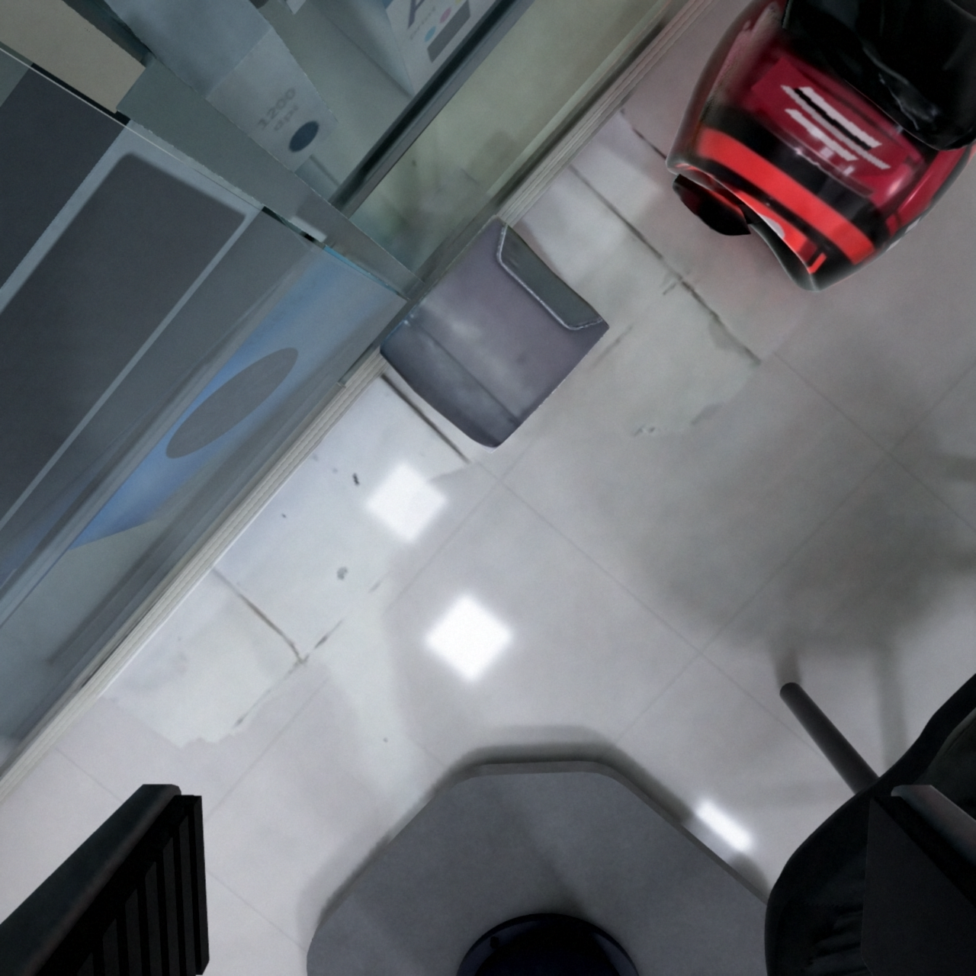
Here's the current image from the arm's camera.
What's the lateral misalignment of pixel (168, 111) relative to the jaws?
0.113 m to the left

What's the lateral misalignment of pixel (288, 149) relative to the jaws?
0.119 m to the left

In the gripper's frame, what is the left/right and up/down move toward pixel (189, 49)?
0.136 m to the left, 0.202 m up

